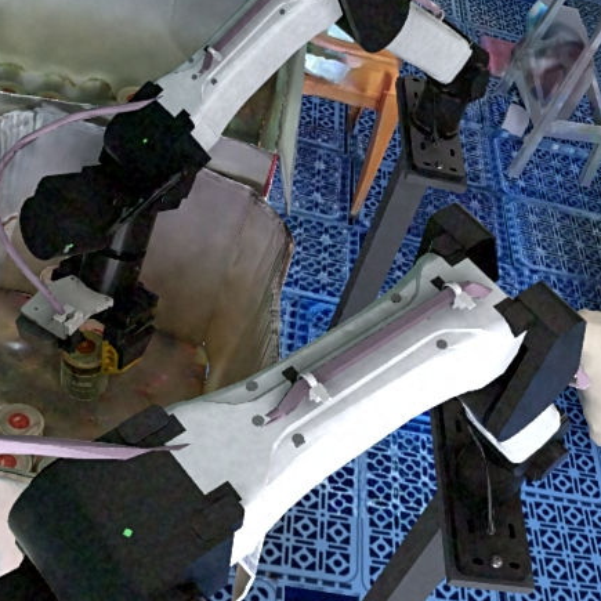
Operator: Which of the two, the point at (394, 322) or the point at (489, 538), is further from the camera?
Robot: The point at (489, 538).
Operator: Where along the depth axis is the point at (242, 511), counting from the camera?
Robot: Approximately 14.2 inches.
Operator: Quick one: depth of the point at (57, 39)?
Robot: 50.1 inches from the camera.
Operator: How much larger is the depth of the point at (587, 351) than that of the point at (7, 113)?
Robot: Depth difference is 43.8 inches.
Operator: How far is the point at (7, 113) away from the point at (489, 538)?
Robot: I'd say 24.7 inches.
